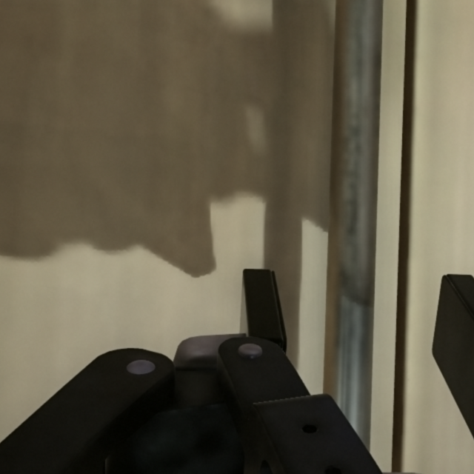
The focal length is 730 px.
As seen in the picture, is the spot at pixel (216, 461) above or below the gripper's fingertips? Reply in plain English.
The spot at pixel (216, 461) appears below the gripper's fingertips in the picture.
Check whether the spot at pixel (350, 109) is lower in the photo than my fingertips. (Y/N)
N.
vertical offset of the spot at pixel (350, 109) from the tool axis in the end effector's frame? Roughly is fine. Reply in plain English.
For the arm to point straight at the spot at pixel (350, 109), its up/down shift in the gripper's own frame is 4 cm up.
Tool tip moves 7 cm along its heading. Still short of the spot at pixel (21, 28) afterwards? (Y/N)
N.
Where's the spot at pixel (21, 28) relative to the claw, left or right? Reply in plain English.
To line up with the spot at pixel (21, 28), the gripper must shift left.
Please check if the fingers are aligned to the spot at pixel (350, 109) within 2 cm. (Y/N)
N.
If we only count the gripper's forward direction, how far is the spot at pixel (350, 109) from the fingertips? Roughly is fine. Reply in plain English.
The along-axis distance from the fingertips to the spot at pixel (350, 109) works out to 2 cm.
